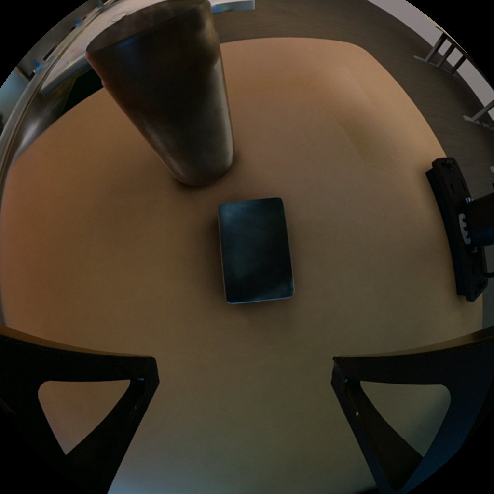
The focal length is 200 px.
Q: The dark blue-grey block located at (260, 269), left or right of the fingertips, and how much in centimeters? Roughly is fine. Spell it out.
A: One centimetre right
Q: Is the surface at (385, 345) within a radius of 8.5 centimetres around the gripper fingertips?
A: No
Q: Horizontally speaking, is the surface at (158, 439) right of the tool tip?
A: No
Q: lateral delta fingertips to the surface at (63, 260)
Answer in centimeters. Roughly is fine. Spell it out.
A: Twenty-five centimetres left
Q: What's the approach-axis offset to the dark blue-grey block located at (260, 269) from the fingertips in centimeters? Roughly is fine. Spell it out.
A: Eight centimetres
